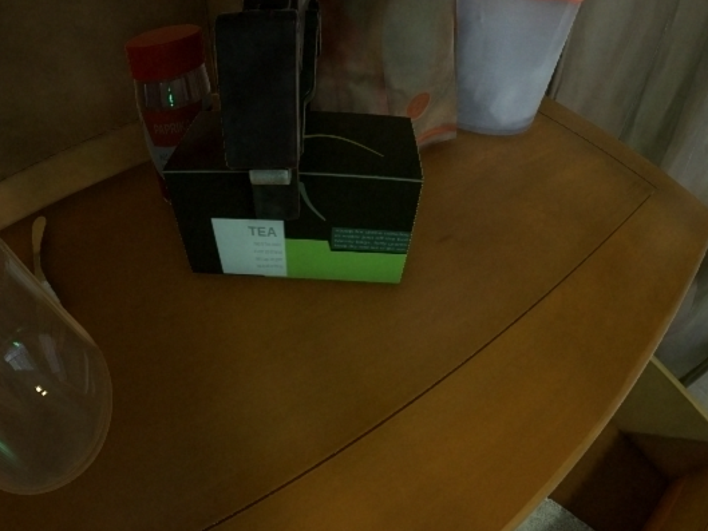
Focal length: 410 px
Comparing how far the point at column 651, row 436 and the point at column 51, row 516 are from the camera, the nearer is the point at column 51, row 516.
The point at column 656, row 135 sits 713 millimetres from the camera.
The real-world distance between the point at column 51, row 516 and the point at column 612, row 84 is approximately 1160 millimetres.
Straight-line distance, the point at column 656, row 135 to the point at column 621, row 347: 773 millimetres.
